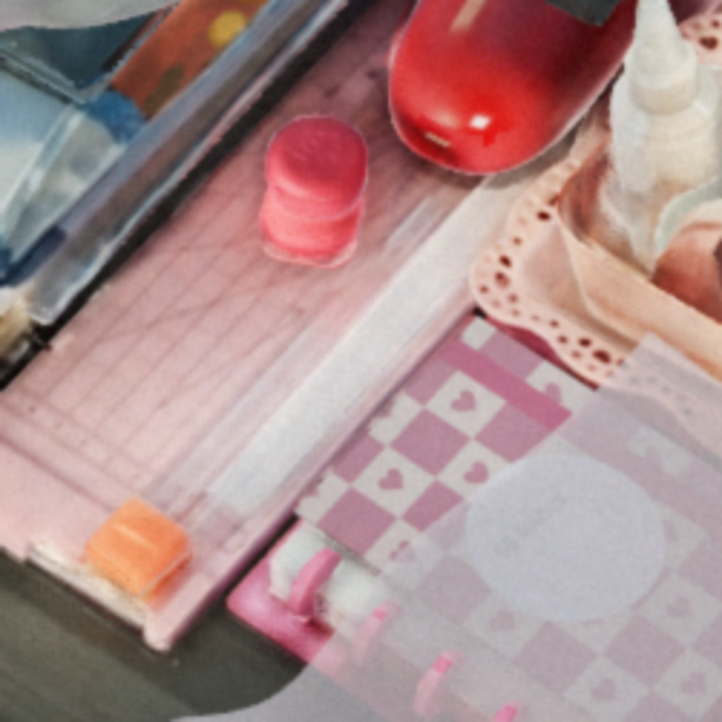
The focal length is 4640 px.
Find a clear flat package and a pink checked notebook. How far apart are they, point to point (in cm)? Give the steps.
Clear flat package: pixel (76, 266), depth ≈ 142.4 cm
Pink checked notebook: pixel (481, 395), depth ≈ 143.2 cm
Offset across the image ≈ 13.1 cm
Depth offset = 143.2 - 142.4 = 0.8 cm
Distance = √(offset across the image² + depth offset²) = √(13.1² + 0.8²) = 13.1 cm
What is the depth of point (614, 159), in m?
1.467
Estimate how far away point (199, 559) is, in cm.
140.0
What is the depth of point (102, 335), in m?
1.448
